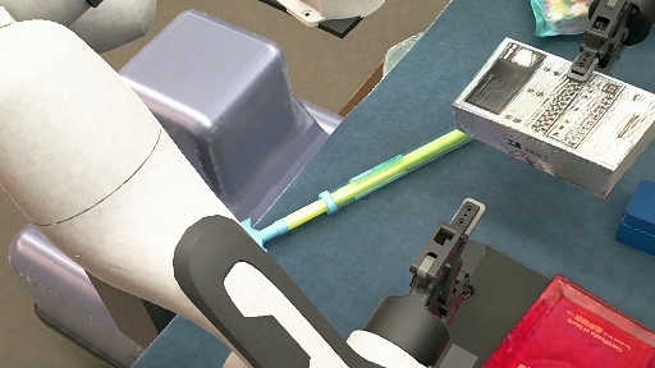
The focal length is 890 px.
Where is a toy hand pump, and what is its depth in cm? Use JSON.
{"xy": [404, 159], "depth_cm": 116.9}
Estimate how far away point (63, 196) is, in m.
0.56
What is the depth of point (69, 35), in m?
0.57
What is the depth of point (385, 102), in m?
1.27
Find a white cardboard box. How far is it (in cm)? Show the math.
Location: (600, 132)
Edge pixels: (476, 74), (642, 153)
Size in the image = √((642 - 476)² + (153 - 74)²) = 184 px
Actual size ≈ 19.2 cm
Distance = focal length × actual size / size in the image = 890 × 19.2 / 184 = 92.9 cm
